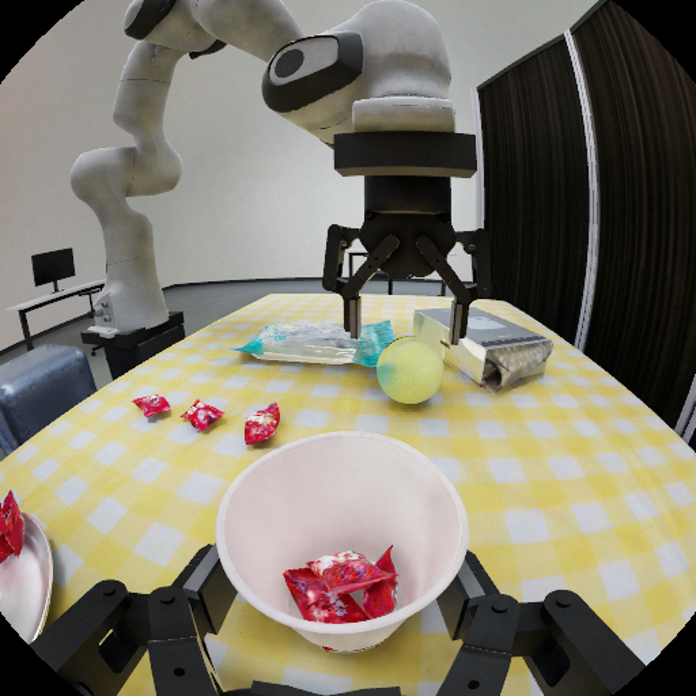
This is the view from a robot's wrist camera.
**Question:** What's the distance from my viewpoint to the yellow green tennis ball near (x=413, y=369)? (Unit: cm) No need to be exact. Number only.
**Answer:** 26

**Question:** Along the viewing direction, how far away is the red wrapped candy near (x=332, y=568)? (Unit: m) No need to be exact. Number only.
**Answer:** 0.10

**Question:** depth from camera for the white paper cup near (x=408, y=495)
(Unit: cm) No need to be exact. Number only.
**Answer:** 11

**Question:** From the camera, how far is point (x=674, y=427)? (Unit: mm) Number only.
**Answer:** 377

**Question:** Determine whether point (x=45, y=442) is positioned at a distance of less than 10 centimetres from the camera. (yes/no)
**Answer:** no

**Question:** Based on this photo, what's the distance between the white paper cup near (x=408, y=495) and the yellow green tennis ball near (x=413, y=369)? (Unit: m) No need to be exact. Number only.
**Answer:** 0.16

